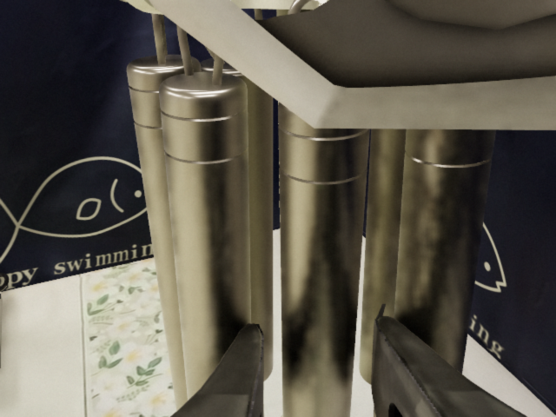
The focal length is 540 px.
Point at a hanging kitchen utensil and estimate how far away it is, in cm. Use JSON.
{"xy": [194, 101], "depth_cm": 8.6}
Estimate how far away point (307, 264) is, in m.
0.094
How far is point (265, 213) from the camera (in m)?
0.147
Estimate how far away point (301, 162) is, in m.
0.085
